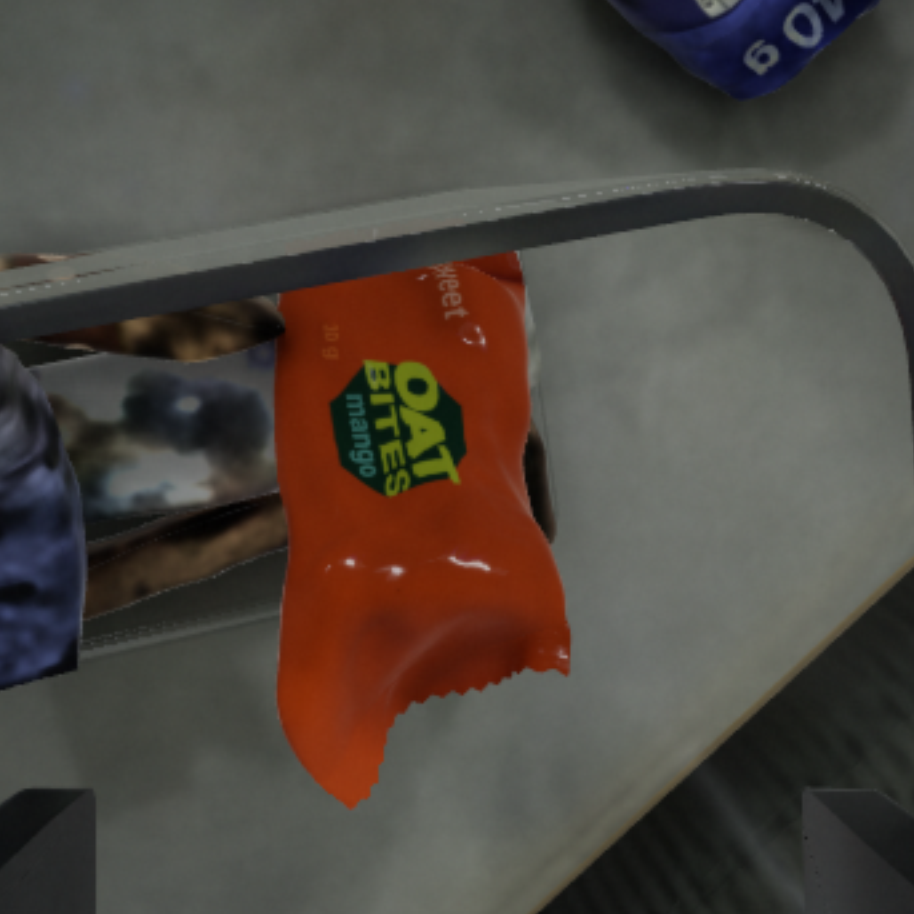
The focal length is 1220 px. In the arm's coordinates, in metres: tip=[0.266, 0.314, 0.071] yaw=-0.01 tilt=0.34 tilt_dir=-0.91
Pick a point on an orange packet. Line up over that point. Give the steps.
Orange packet: pixel (411, 491)
Spot straight below the gripper: (344, 578)
Gap right in the image ≈ 0.013 m
Gap up in the image ≈ 0.011 m
Image right, in the arm's axes = (cos(yaw), sin(yaw)) = (cos(-0.01), sin(-0.01)) = (1.000, -0.010)
Image up, in the arm's axes = (-sin(yaw), cos(yaw)) = (0.010, 1.000)
Move = gap right × image right + gap up × image up = 0.013 × (1.000, -0.010) + 0.011 × (0.010, 1.000) = (0.013, 0.011) m
Target = tip + move = (0.266, 0.314) + (0.013, 0.011) = (0.279, 0.325) m
Length of the move = √(0.013² + 0.011²) = 0.017 m
Lined up before moving (within 0.02 m)? 0.017 < 0.02, so yes
